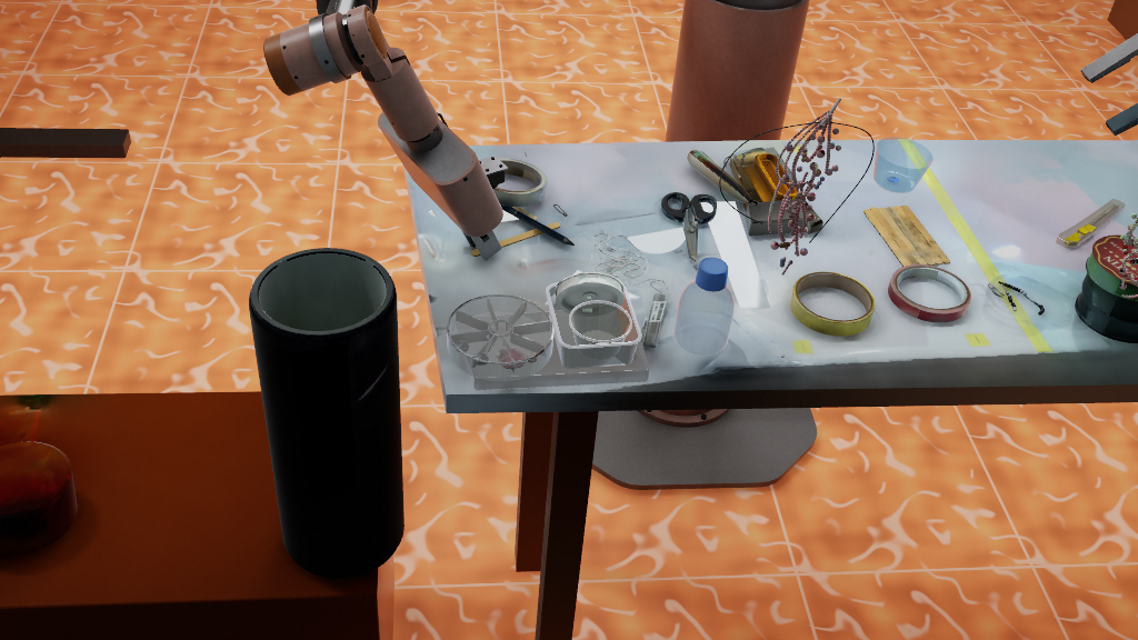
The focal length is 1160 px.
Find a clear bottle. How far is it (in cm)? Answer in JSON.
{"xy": [702, 316], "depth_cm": 111.3}
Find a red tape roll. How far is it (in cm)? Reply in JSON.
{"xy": [965, 301], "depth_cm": 122.1}
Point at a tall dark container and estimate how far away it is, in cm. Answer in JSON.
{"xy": [335, 520], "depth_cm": 124.5}
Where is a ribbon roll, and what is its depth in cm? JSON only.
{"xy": [1126, 307], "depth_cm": 118.7}
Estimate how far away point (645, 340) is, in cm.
115.1
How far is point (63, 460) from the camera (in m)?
1.336
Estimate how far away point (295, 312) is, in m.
1.207
